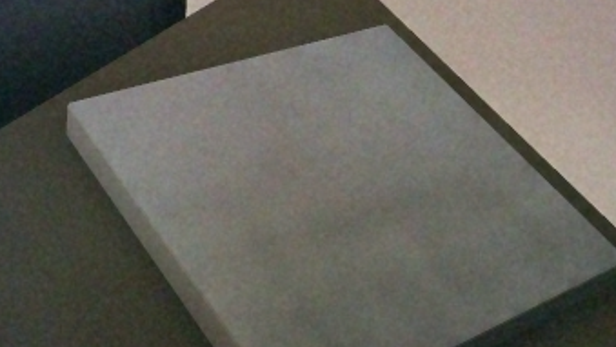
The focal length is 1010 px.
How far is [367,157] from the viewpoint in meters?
0.278

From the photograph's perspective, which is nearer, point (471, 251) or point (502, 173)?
point (471, 251)

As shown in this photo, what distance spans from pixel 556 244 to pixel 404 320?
0.180ft

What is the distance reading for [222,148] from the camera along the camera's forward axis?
26.8cm

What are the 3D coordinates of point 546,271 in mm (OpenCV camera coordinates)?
(61, 25, 260)

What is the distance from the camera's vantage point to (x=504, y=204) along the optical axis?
0.903 ft

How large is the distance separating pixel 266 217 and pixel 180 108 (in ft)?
0.144

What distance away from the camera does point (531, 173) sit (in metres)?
0.287

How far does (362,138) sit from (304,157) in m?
0.020

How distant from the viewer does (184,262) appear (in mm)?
238

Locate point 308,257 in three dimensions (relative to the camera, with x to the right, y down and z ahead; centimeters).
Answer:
(0.0, 2.0, 24.7)

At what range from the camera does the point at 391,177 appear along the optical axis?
0.898 ft

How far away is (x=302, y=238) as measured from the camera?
25.1 cm

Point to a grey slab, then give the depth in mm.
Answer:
(293, 168), 268 mm

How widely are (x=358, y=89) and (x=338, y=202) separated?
4.9cm

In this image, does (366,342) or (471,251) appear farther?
(471,251)

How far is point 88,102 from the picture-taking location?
27.1 cm

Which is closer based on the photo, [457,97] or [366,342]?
[366,342]
